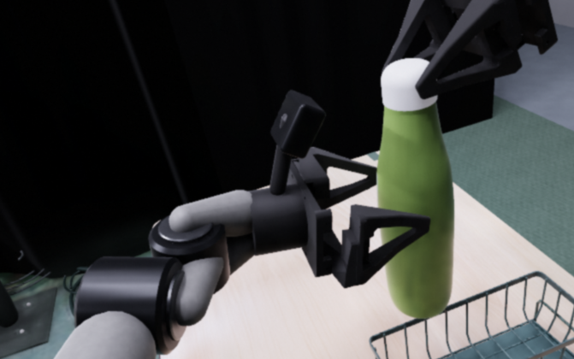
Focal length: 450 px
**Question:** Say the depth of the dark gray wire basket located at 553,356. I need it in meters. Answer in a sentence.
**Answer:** The dark gray wire basket located at 553,356 appears at a camera distance of 0.54 metres.

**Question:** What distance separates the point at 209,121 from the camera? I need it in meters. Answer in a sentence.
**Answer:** The point at 209,121 has a depth from the camera of 2.00 metres.

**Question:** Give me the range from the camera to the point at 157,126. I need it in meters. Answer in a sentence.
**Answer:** The distance between the lens and the point at 157,126 is 1.82 metres.

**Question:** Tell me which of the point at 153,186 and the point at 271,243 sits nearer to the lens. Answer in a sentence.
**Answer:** For the point at 153,186 versus the point at 271,243, closer to the camera is the point at 271,243.

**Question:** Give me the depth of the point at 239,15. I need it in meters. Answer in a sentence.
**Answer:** The photo places the point at 239,15 at a depth of 1.82 metres.

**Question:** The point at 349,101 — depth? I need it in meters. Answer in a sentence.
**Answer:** Seen from the camera, the point at 349,101 lies at a depth of 2.17 metres.

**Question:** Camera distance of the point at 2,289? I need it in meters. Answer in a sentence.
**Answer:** The range from the camera to the point at 2,289 is 1.70 metres.

